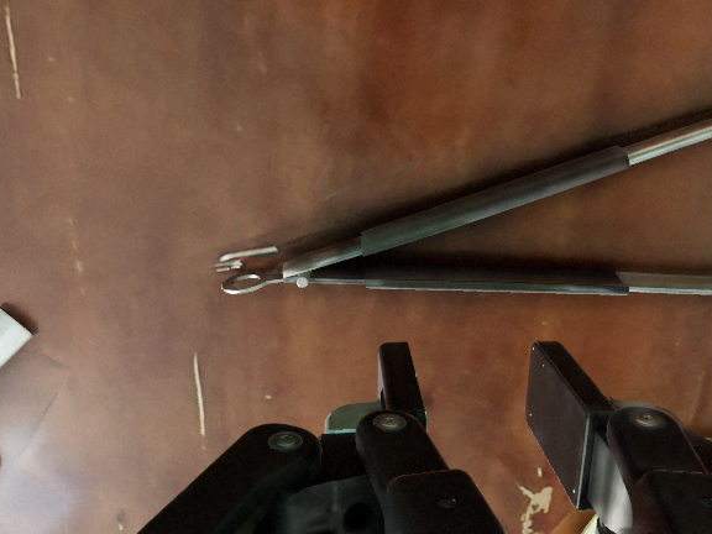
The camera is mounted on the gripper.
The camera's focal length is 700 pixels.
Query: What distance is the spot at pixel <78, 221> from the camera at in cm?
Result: roughly 31.7 centimeters
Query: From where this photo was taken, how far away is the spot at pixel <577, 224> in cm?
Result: roughly 31.6 centimeters
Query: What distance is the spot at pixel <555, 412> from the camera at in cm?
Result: roughly 15.1 centimeters
